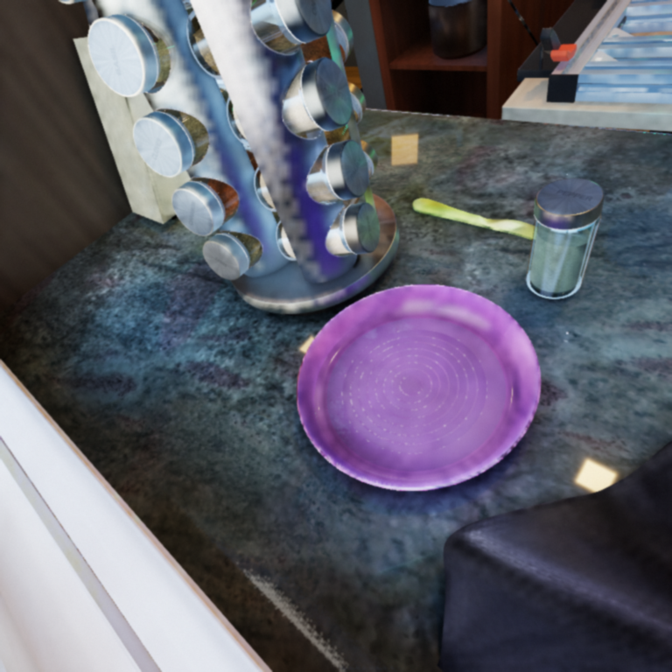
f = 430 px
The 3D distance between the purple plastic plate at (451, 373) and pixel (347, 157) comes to 19 centimetres.
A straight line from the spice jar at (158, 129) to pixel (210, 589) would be 33 centimetres long.
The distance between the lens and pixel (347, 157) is 33 centimetres.
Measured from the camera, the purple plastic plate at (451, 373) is 35 centimetres away.
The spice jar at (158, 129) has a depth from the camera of 31 centimetres.
